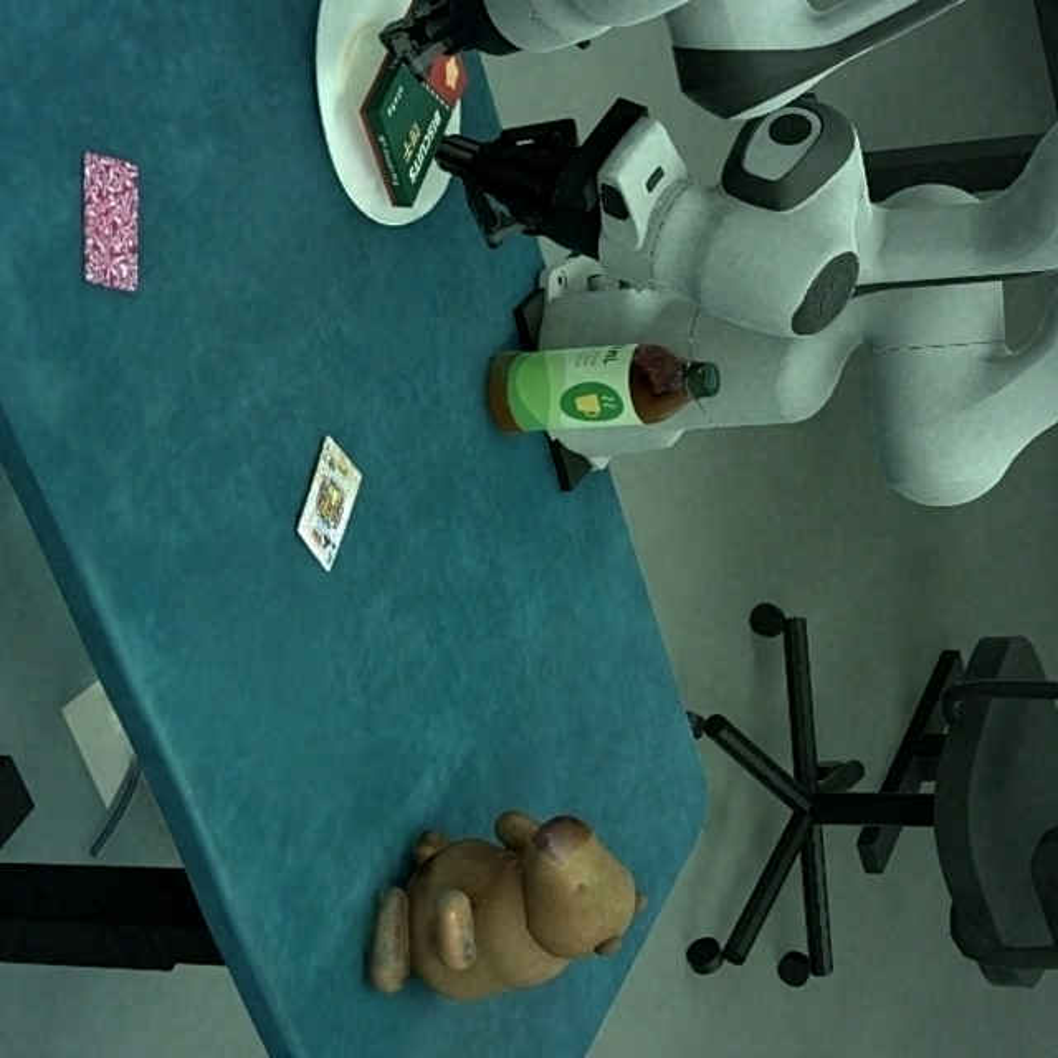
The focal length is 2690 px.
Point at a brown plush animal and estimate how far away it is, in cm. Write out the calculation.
Location: (473, 896)
Edge pixels: (372, 934), (629, 872)
Size in pixels = sqrt((629 - 372)^2 + (934 - 872)^2) = 264 px
Physical size ≈ 19.8 cm
Depth = focal length * physical size / size in pixels = 2690 * 19.8 / 264 = 201.8 cm
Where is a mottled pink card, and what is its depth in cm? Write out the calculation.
Location: (119, 235)
Edge pixels: (110, 157), (110, 287)
Size in pixels = 287 - 157 = 130 px
Physical size ≈ 8.6 cm
Depth = focal length * physical size / size in pixels = 2690 * 8.6 / 130 = 178.0 cm
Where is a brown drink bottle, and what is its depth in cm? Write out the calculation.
Location: (605, 376)
Edge pixels: (486, 395), (689, 380)
Size in pixels = sqrt((689 - 486)^2 + (395 - 380)^2) = 204 px
Physical size ≈ 17.3 cm
Depth = focal length * physical size / size in pixels = 2690 * 17.3 / 204 = 228.1 cm
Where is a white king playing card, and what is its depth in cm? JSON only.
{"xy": [338, 485], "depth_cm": 199.4}
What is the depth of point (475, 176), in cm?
205.7
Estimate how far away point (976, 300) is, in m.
2.121
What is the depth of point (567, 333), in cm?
226.3
